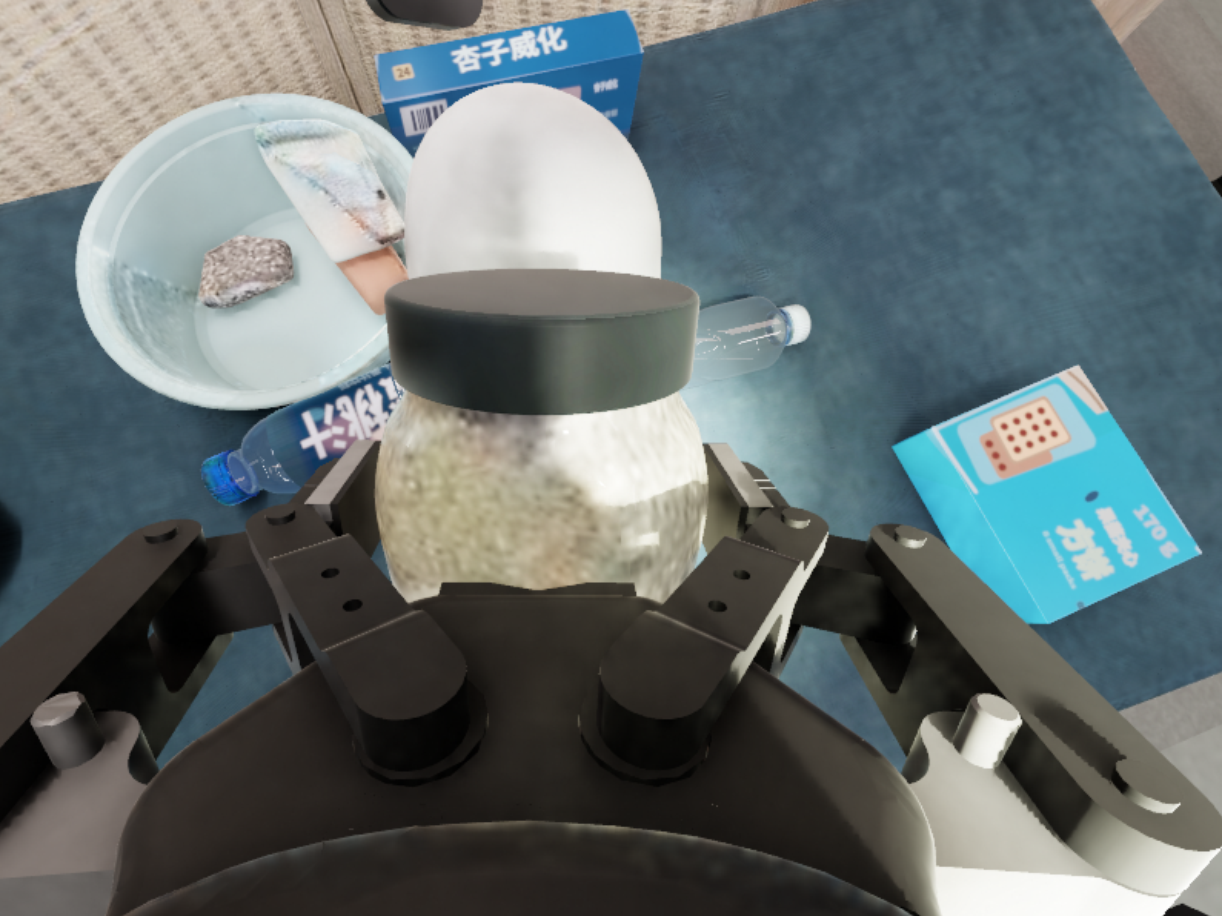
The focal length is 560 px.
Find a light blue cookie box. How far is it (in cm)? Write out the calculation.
Pixel: (1047, 538)
Edge pixels: (990, 402), (1103, 598)
Size in pixels = √((1103 − 990)² + (598 − 402)²) = 226 px
Real size ≈ 16.0 cm
Distance from the camera = focal length × real size / size in pixels = 560 × 16.0 / 226 = 39.6 cm
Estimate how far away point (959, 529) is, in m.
0.445
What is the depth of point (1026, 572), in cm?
40.9
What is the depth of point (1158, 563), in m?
0.413
